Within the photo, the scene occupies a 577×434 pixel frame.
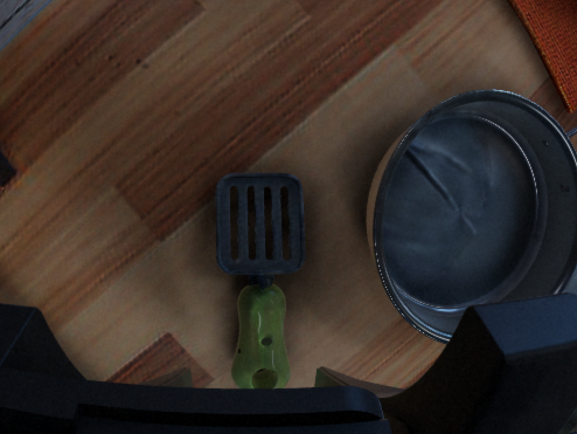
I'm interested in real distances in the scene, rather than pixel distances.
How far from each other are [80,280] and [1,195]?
2.01 inches

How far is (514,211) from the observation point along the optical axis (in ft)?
0.620

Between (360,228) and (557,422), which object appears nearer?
(557,422)

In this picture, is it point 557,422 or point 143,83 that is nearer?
point 557,422

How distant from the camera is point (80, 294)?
0.176 m

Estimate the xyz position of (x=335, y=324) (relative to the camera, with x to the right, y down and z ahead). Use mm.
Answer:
(20, 46, 188)

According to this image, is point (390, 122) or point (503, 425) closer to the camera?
point (503, 425)

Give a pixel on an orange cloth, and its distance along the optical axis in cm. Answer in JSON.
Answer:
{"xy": [550, 11], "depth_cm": 17.2}

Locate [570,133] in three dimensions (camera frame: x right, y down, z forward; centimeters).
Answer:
(12.1, -3.2, 16.3)

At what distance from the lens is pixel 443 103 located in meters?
0.150

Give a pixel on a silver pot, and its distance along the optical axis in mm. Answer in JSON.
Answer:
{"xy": [488, 220], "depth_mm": 188}

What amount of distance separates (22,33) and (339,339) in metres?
0.192

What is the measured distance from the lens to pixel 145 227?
0.175 m

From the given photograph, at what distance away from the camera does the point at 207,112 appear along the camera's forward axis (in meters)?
0.171

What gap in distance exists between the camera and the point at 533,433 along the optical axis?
0.180ft

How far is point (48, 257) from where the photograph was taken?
0.565 ft

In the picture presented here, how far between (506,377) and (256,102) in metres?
0.146

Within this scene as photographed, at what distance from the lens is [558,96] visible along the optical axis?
0.609 feet
